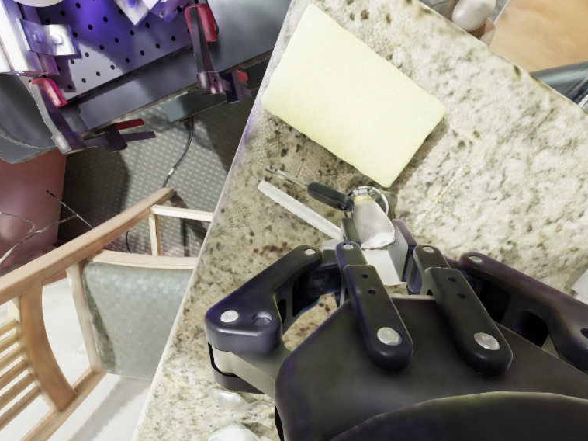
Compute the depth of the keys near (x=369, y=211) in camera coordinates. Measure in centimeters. 16.4 centimeters
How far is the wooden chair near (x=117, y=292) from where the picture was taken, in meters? 0.685 meters
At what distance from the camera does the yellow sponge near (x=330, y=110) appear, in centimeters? 18.5 centimeters
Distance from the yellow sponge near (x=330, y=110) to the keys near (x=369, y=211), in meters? 0.078 meters
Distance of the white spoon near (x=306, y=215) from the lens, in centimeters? 23.5 centimeters
